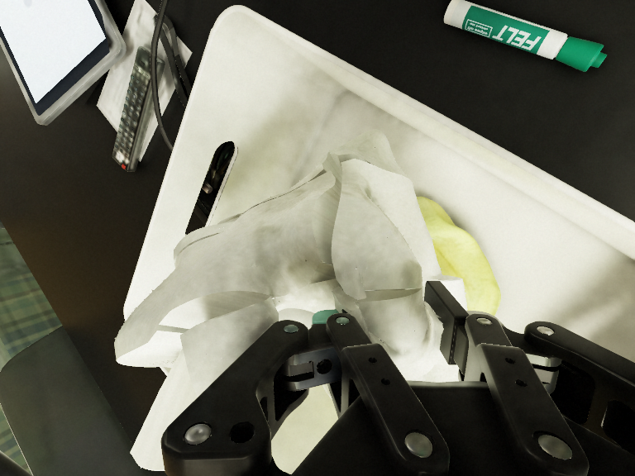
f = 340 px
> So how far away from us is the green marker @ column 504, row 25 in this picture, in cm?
roughly 26 cm
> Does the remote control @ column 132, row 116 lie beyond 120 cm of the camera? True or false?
false
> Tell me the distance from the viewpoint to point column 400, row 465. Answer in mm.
roughly 66 mm
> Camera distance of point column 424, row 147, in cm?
roughly 32 cm
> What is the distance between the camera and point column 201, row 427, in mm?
roughly 77 mm
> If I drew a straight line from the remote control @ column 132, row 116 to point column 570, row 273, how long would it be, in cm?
roughly 56 cm
